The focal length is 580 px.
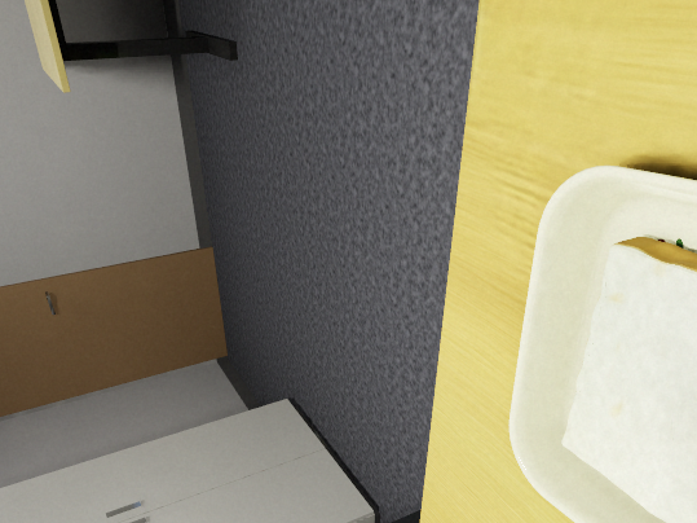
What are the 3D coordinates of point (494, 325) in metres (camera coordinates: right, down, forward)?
(0.081, 0.039, 0.313)

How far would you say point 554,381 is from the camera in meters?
0.263

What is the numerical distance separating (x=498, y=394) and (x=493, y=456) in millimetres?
43

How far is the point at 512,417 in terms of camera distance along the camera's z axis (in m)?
0.268

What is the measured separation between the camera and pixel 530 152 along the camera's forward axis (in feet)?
0.904

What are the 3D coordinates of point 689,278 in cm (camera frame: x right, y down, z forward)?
(11.3, 0.9, 19.3)

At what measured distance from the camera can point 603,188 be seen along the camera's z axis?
224mm

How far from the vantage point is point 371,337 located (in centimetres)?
208.2

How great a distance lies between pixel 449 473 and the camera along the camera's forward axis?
14.81 inches

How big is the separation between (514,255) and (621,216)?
0.066 meters

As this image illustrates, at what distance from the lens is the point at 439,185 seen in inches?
62.71

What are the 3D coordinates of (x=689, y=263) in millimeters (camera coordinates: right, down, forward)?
(116, 4, 200)

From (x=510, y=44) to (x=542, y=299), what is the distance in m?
0.113

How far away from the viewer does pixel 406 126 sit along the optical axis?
1.682m

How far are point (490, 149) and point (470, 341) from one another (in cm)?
10.5

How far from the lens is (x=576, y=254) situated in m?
0.243
